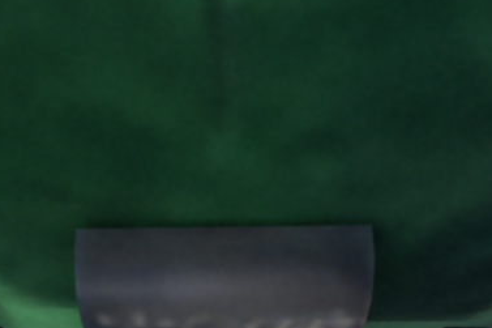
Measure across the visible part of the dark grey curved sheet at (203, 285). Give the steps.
True size ~ 6.7 cm
Edge pixels: (75, 287), (373, 283)
Apparent size = sqrt((373 - 75)**2 + (287 - 283)**2) = 298 px
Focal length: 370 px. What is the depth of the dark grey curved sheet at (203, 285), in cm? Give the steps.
Depth = focal length * true size / apparent size = 370 * 6.7 / 298 = 8.3 cm
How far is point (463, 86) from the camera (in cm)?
6.5
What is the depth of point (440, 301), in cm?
11.0
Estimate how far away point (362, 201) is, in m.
0.083
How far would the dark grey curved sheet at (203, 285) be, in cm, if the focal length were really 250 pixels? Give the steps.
Depth = focal length * true size / apparent size = 250 * 6.7 / 298 = 5.6 cm
